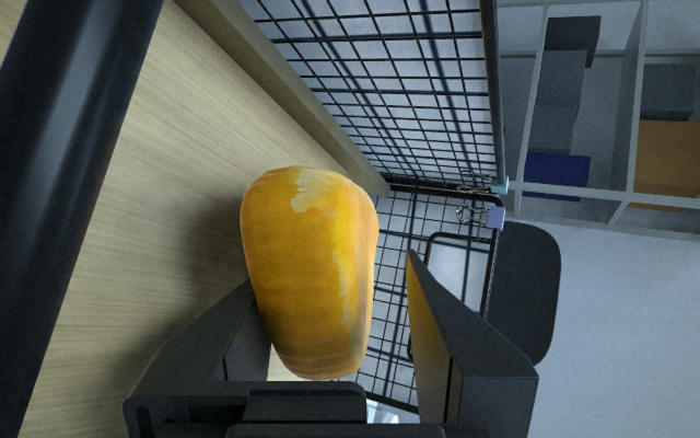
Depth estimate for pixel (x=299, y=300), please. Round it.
Roughly 14 centimetres
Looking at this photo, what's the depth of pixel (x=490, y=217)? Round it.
Roughly 30 centimetres
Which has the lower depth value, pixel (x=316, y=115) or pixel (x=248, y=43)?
Pixel (x=248, y=43)
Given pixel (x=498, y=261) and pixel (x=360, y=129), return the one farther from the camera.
Pixel (x=498, y=261)
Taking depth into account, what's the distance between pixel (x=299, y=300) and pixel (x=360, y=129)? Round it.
Roughly 15 centimetres
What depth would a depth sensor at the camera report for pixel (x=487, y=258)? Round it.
Roughly 30 centimetres
